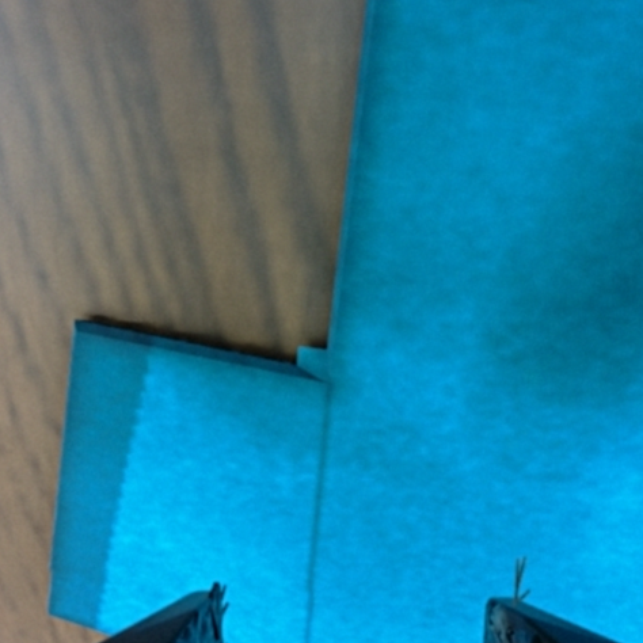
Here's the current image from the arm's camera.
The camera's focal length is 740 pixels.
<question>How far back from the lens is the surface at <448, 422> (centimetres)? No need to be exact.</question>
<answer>15 centimeters.</answer>
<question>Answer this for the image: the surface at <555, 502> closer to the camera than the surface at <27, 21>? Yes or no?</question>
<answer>No.</answer>
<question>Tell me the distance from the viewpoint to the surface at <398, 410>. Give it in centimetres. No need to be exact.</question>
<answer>15 centimeters.</answer>
